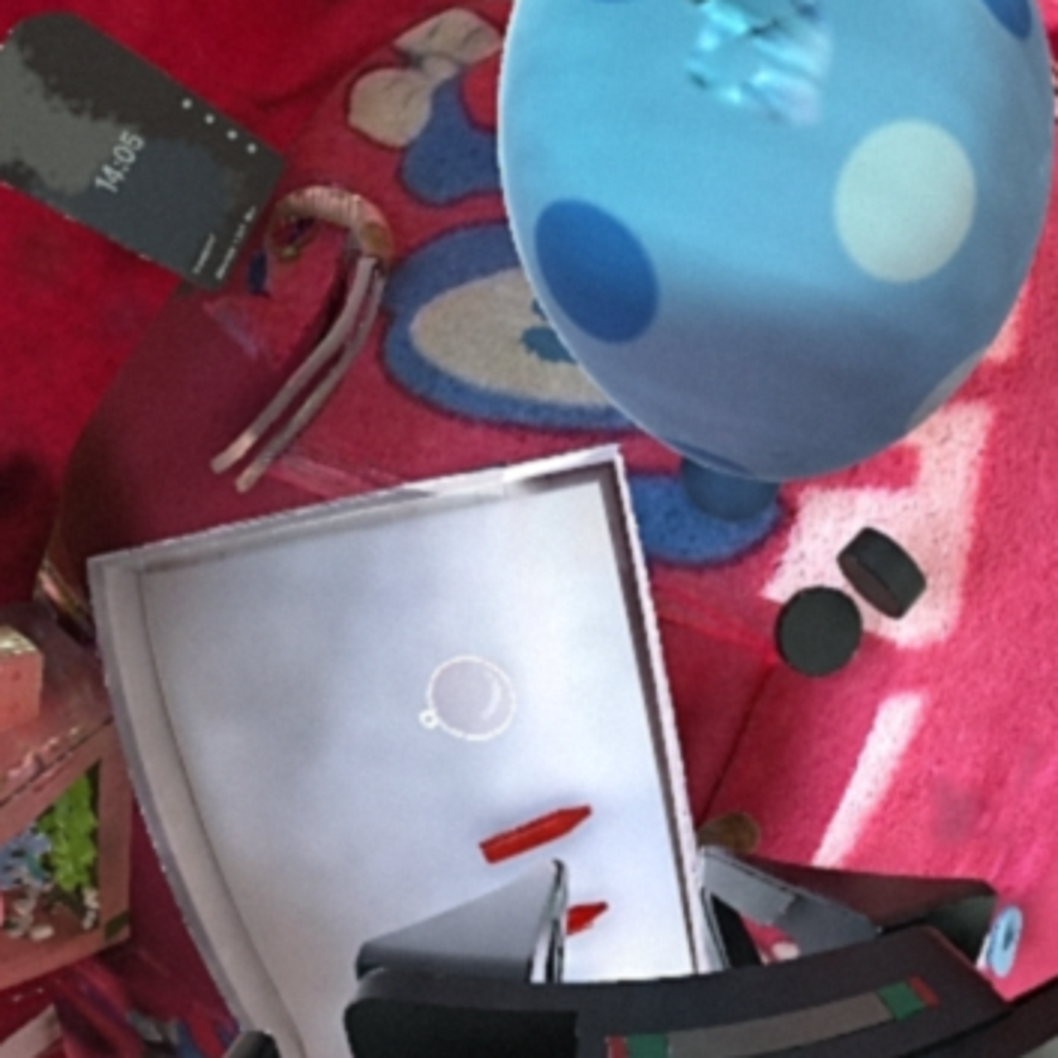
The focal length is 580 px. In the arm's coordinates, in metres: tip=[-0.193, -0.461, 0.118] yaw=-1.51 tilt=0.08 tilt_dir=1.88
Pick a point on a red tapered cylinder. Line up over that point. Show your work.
Red tapered cylinder: at (540, 831)
Spot straight below the gripper: (624, 776)
Error right in the image ≈ -0.028 m
Error up in the image ≈ -0.017 m
Image right, in the arm's axes = (cos(yaw), sin(yaw)) = (cos(-1.51), sin(-1.51)) = (0.061, -0.998)
Image up, in the arm's axes = (-sin(yaw), cos(yaw)) = (0.998, 0.061)
Move = error right × image right + error up × image up = -0.028 × (0.061, -0.998) + (-0.017) × (0.998, 0.061) = (-0.019, 0.027) m
Goal = tip + move = (-0.193, -0.461) + (-0.019, 0.027) = (-0.212, -0.434) m
Length of the move = √((-0.019)² + 0.027²) = 0.033 m
Lined up to begin with (within 0.02 m)? 0.033 ≥ 0.02, so no
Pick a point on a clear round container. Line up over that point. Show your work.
Clear round container: at (466, 708)
Spot straight below the gripper: (624, 776)
Error right in the image ≈ -0.054 m
Error up in the image ≈ 0.025 m
Image right, in the arm's axes = (cos(yaw), sin(yaw)) = (cos(-1.51), sin(-1.51)) = (0.061, -0.998)
Image up, in the arm's axes = (-sin(yaw), cos(yaw)) = (0.998, 0.061)
Move = error right × image right + error up × image up = -0.054 × (0.061, -0.998) + 0.025 × (0.998, 0.061) = (0.022, 0.055) m
Goal = tip + move = (-0.193, -0.461) + (0.022, 0.055) = (-0.171, -0.406) m
Length of the move = √(0.022² + 0.055²) = 0.059 m
Lined up to begin with (within 0.02 m)? 0.059 ≥ 0.02, so no
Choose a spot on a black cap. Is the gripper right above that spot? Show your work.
Black cap: at (876, 555)
Spot straight below the gripper: (624, 776)
Error right in the image ≈ 0.078 m
Error up in the image ≈ 0.077 m
Image right, in the arm's axes = (cos(yaw), sin(yaw)) = (cos(-1.51), sin(-1.51)) = (0.061, -0.998)
Image up, in the arm's axes = (-sin(yaw), cos(yaw)) = (0.998, 0.061)
Move = error right × image right + error up × image up = 0.078 × (0.061, -0.998) + 0.077 × (0.998, 0.061) = (0.082, -0.073) m
Goal = tip + move = (-0.193, -0.461) + (0.082, -0.073) = (-0.111, -0.534) m
Length of the move = √(0.082² + (-0.073)²) = 0.110 m
Lined up (within 0.02 m)? 0.110 ≥ 0.02, so no
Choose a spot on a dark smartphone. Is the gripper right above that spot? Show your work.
Dark smartphone: at (190, 184)
Spot straight below the gripper: (624, 776)
Error right in the image ≈ -0.174 m
Error up in the image ≈ 0.225 m
Image right, in the arm's axes = (cos(yaw), sin(yaw)) = (cos(-1.51), sin(-1.51)) = (0.061, -0.998)
Image up, in the arm's axes = (-sin(yaw), cos(yaw)) = (0.998, 0.061)
Move = error right × image right + error up × image up = -0.174 × (0.061, -0.998) + 0.225 × (0.998, 0.061) = (0.214, 0.187) m
Goal = tip + move = (-0.193, -0.461) + (0.214, 0.187) = (0.021, -0.274) m
Length of the move = √(0.214² + 0.187²) = 0.284 m
Lined up (within 0.02 m)? 0.284 ≥ 0.02, so no
